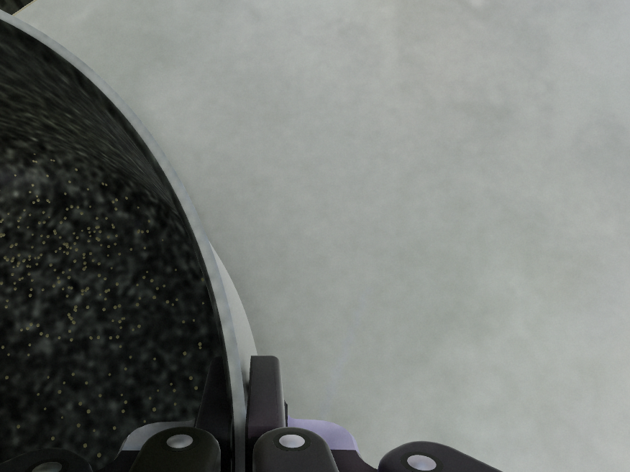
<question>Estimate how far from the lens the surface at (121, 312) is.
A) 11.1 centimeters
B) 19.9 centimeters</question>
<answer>B</answer>
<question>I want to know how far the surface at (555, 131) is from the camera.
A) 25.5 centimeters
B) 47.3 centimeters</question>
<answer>A</answer>
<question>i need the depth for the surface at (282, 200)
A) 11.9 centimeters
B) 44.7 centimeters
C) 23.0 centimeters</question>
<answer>C</answer>
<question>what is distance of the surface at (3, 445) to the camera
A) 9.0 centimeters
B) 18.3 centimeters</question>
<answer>B</answer>
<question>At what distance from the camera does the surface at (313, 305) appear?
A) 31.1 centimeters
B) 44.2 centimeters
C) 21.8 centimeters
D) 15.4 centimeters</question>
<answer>C</answer>
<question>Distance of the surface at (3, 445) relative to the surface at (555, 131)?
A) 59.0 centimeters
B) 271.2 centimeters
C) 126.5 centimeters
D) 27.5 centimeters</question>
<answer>D</answer>
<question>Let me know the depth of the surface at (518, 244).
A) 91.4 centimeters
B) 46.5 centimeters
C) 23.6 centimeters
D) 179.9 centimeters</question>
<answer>C</answer>
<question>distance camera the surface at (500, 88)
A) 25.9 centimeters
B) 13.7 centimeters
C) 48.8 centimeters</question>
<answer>A</answer>
